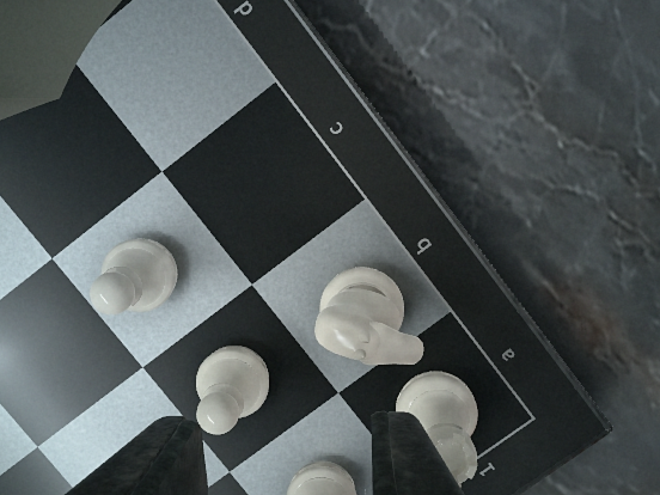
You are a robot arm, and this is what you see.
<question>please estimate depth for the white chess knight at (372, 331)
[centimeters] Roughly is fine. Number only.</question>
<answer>13</answer>
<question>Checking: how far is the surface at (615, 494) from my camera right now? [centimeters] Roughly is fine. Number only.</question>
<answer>19</answer>
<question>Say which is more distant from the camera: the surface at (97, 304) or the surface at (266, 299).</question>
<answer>surface at (266, 299)</answer>
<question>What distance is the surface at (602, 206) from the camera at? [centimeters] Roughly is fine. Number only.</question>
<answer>17</answer>
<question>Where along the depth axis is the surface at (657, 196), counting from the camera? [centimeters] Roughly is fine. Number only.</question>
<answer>17</answer>
